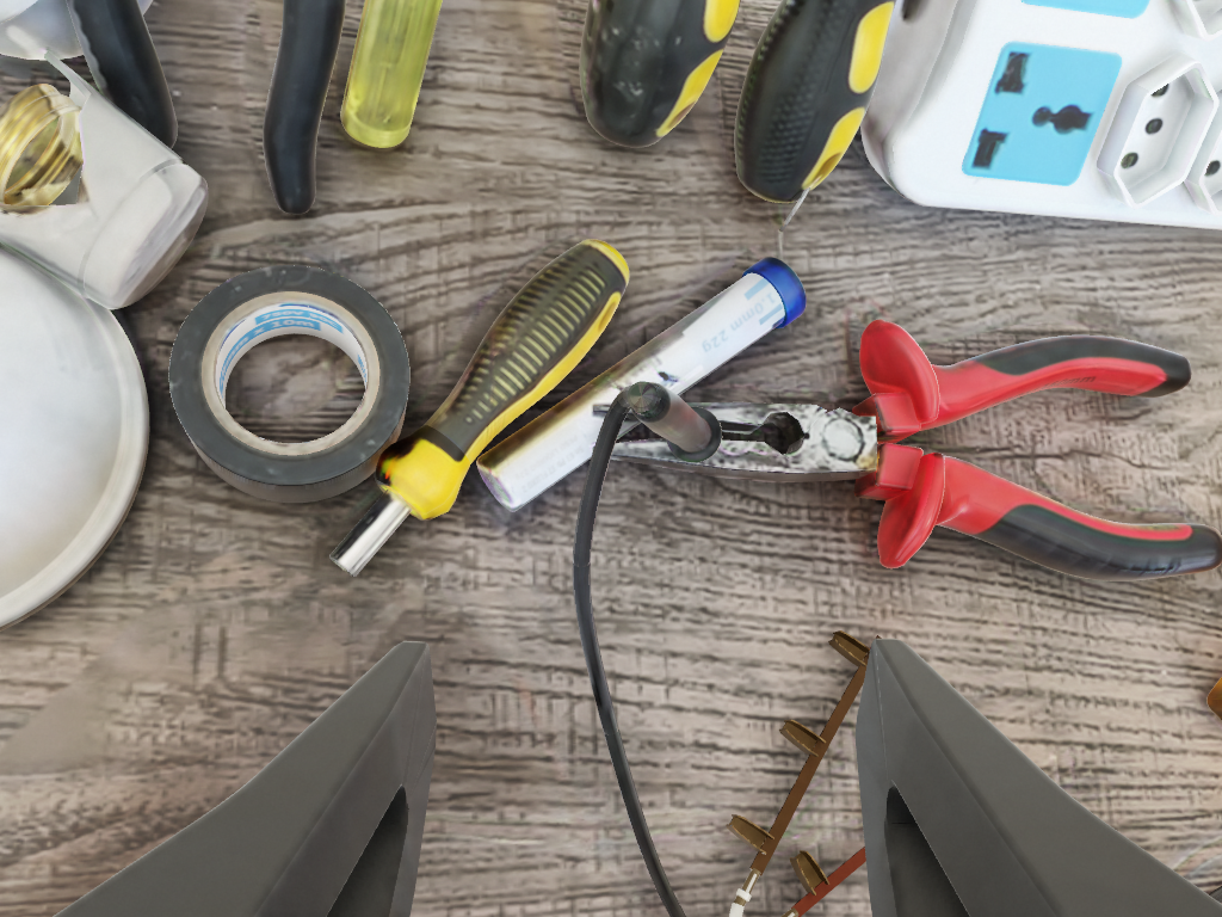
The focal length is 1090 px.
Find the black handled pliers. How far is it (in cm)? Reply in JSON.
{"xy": [297, 67], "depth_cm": 22.5}
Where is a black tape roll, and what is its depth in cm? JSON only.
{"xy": [201, 356], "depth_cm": 22.9}
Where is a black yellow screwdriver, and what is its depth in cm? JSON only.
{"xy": [790, 122], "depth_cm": 25.7}
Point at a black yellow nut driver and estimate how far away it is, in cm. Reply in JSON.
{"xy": [587, 295], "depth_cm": 25.0}
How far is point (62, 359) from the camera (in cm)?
21.2
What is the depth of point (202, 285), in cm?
25.2
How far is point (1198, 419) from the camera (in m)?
0.306
